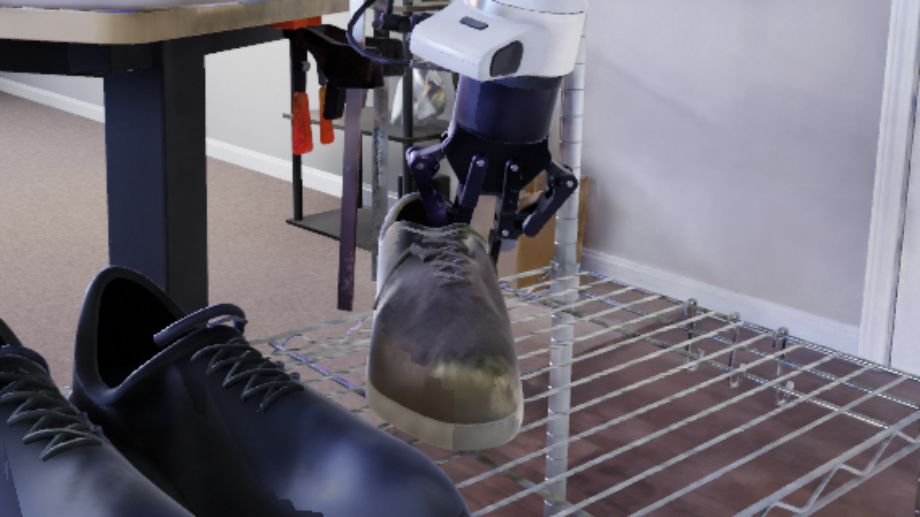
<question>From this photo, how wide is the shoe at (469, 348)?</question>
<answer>9.3 centimeters</answer>
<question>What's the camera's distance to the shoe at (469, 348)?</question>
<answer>65.3 centimeters</answer>
